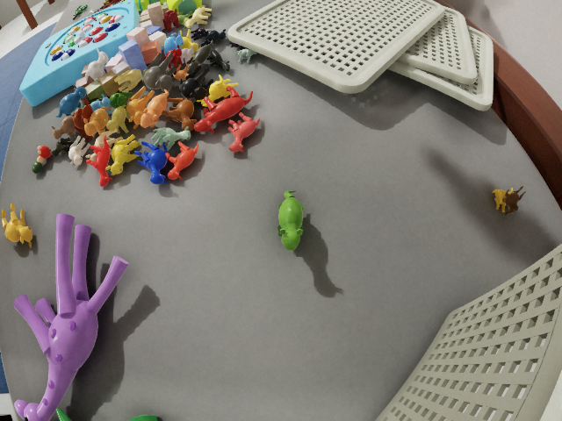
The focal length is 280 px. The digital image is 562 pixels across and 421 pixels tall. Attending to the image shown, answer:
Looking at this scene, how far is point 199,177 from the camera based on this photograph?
20.9cm

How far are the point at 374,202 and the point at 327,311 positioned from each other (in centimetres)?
9.0

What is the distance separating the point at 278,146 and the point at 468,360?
7.84 inches

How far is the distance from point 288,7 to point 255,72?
0.122 metres

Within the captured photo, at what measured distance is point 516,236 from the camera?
0.635ft

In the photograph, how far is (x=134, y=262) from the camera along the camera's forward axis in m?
0.180

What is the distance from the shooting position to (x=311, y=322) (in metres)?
0.168

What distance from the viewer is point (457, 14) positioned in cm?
27.3

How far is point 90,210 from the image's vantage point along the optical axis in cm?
19.5

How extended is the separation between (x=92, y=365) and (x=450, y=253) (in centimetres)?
28.5

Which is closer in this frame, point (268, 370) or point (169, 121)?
point (268, 370)

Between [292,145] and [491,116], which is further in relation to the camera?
[491,116]

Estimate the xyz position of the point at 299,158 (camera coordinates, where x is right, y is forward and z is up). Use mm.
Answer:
(15, 218, 42)

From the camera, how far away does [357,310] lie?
6.73 inches

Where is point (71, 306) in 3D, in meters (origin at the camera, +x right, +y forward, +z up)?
(-0.136, 0.136, -0.063)

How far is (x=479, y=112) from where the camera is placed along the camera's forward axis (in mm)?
257

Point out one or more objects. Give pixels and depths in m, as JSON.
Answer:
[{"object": "purple giraffe toy", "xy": [76, 305], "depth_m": 0.141}, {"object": "basket lid", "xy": [370, 67], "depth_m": 0.223}, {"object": "small toy animal", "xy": [154, 164], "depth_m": 0.199}]

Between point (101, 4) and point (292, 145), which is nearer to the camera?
point (292, 145)
